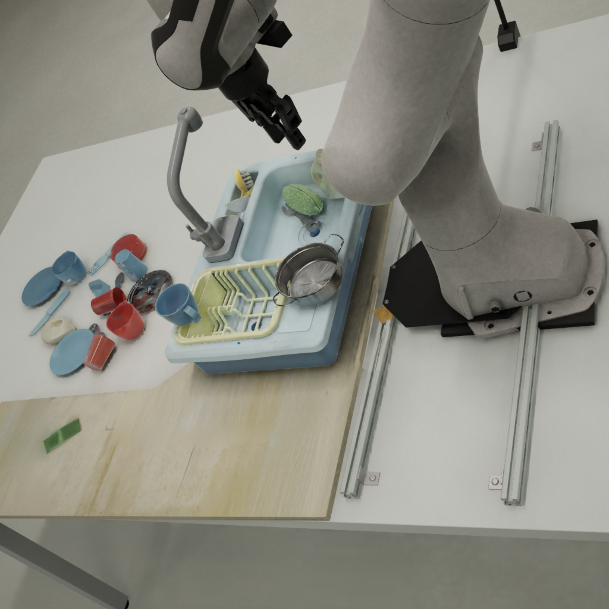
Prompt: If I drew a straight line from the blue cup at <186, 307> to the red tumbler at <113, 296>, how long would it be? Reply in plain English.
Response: The distance separating the blue cup at <186, 307> and the red tumbler at <113, 296> is roughly 0.37 m.

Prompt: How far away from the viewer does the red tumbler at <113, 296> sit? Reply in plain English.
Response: Seen from the camera, the red tumbler at <113, 296> lies at a depth of 1.53 m.

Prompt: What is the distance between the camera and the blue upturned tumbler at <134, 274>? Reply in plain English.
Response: From the viewpoint of this photo, the blue upturned tumbler at <134, 274> is 1.54 m away.

